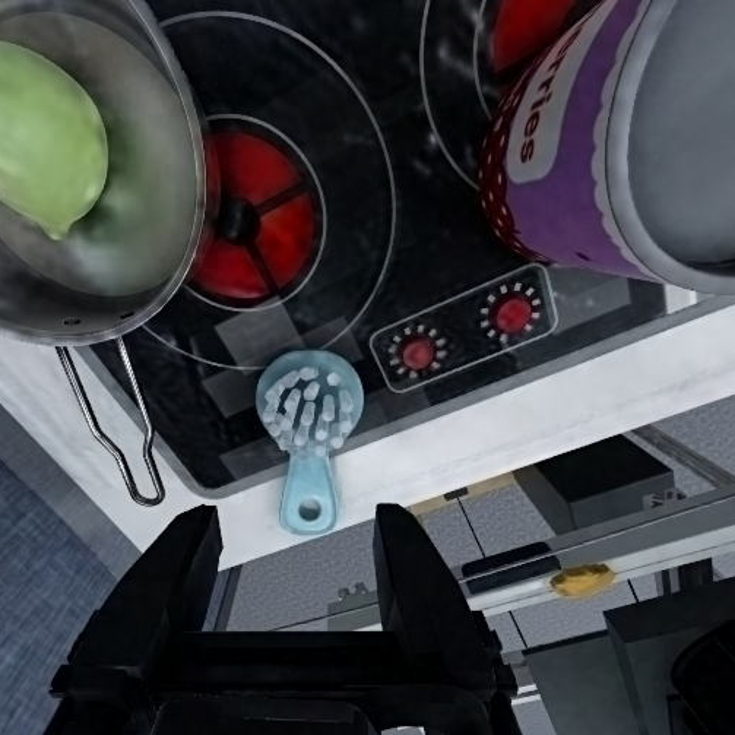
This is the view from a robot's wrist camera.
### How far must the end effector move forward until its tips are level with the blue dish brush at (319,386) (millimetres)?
24mm

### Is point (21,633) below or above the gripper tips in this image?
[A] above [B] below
B

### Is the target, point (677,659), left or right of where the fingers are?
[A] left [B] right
B

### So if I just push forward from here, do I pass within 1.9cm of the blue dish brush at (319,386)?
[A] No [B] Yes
A

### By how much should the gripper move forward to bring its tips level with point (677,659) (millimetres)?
15mm

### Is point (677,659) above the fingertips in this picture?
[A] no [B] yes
A

